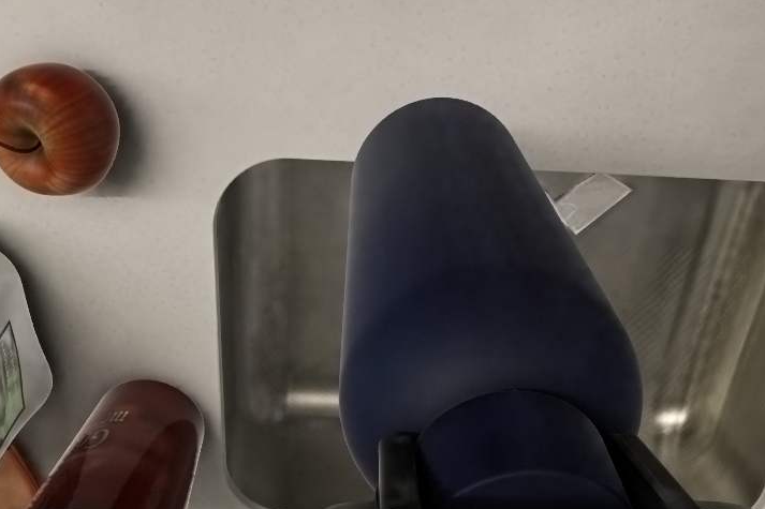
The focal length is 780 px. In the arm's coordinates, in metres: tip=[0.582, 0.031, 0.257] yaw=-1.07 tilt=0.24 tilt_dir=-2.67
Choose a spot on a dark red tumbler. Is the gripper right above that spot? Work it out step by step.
Dark red tumbler: at (149, 489)
Spot straight below the gripper: (438, 197)
Gap right in the image ≈ -0.149 m
Gap up in the image ≈ -0.161 m
Image right, in the arm's axes = (cos(yaw), sin(yaw)) = (cos(-1.07), sin(-1.07)) = (0.480, -0.877)
Image up, in the arm's axes = (-sin(yaw), cos(yaw)) = (0.877, 0.480)
Move = gap right × image right + gap up × image up = -0.149 × (0.480, -0.877) + (-0.161) × (0.877, 0.480) = (-0.213, 0.053) m
Goal = tip + move = (0.582, 0.031) + (-0.213, 0.053) = (0.369, 0.084) m
Length of the move = √((-0.213)² + 0.053²) = 0.219 m
Lined up (within 0.02 m)? 0.219 ≥ 0.02, so no
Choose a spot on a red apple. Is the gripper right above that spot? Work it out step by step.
Red apple: at (32, 107)
Spot straight below the gripper: (438, 197)
Gap right in the image ≈ -0.185 m
Gap up in the image ≈ 0.031 m
Image right, in the arm's axes = (cos(yaw), sin(yaw)) = (cos(-1.07), sin(-1.07)) = (0.480, -0.877)
Image up, in the arm's axes = (-sin(yaw), cos(yaw)) = (0.877, 0.480)
Move = gap right × image right + gap up × image up = -0.185 × (0.480, -0.877) + 0.031 × (0.877, 0.480) = (-0.062, 0.177) m
Goal = tip + move = (0.582, 0.031) + (-0.062, 0.177) = (0.520, 0.208) m
Length of the move = √((-0.062)² + 0.177²) = 0.188 m
Lined up (within 0.02 m)? 0.188 ≥ 0.02, so no
